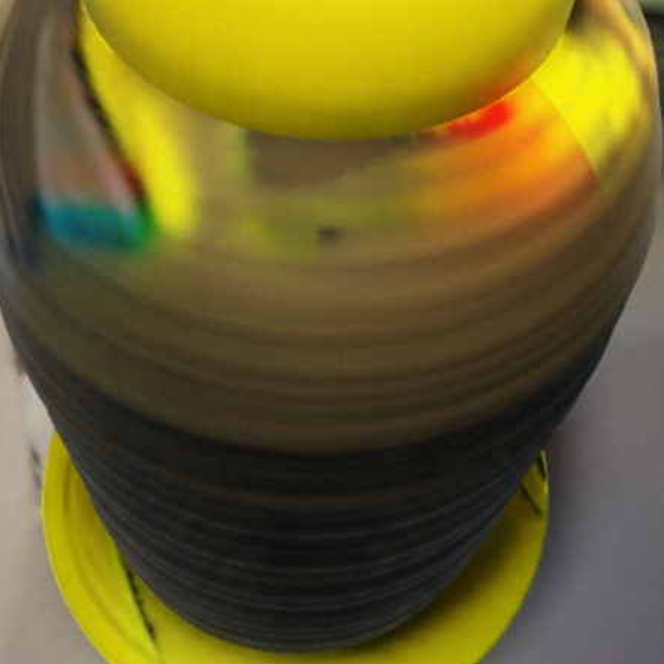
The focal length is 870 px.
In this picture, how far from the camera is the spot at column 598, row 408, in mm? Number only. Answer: 137
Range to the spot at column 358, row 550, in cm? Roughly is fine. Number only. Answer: 7
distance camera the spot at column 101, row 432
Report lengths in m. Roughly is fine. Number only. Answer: 0.06
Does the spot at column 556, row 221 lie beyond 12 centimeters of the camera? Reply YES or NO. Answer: NO
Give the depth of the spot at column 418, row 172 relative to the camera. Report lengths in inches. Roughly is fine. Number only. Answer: 2
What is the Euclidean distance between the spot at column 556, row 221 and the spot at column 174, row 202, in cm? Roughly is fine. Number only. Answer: 2
